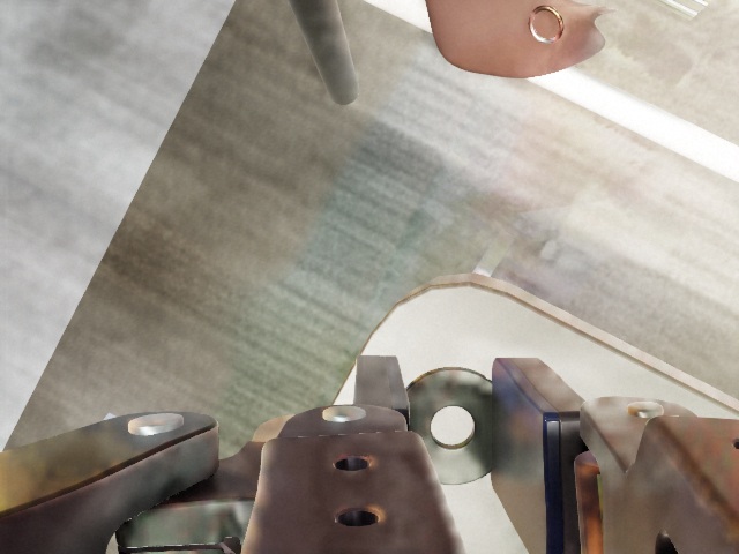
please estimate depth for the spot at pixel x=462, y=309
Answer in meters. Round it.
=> approx. 0.17 m
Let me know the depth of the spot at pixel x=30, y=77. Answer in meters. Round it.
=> approx. 1.04 m
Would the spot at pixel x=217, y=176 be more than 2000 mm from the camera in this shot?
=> no
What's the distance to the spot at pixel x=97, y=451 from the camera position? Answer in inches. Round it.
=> approx. 3 in
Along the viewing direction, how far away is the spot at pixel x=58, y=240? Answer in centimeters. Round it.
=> approx. 104 cm
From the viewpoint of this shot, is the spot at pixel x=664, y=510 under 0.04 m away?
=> no
